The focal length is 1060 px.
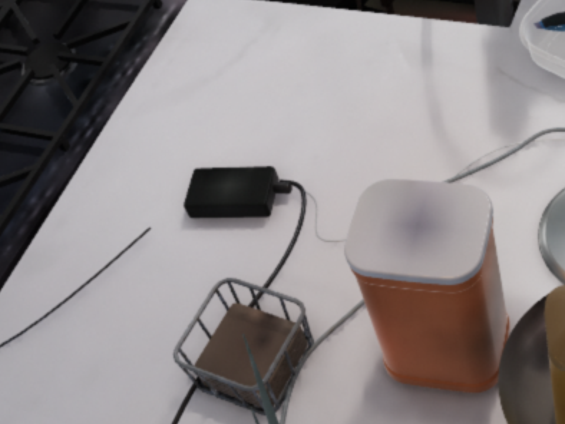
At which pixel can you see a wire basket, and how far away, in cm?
[185, 370], 116.5 cm

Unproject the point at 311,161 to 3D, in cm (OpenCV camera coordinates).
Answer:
(3.8, -6.6, 136.8)

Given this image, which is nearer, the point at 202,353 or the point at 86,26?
the point at 202,353

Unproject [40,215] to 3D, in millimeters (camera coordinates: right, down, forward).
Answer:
(-317, 4, 1421)

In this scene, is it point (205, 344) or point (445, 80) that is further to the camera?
point (445, 80)

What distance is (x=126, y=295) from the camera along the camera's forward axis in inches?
51.52

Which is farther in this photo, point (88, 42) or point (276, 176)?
point (88, 42)

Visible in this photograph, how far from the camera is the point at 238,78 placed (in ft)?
4.912

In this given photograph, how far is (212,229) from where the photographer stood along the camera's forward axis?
133.9cm

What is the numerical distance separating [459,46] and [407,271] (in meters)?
0.562

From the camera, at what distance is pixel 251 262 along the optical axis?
129.1 cm

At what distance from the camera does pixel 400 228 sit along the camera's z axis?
99.1cm

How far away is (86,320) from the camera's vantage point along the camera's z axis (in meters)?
1.301

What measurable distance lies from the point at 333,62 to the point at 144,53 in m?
0.293

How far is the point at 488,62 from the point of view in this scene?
139.7 centimetres

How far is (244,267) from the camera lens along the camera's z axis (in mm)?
1290

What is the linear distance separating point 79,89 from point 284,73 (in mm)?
307

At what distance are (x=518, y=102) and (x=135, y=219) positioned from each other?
0.516 m

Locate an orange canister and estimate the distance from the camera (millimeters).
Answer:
(428,318), 1014 millimeters
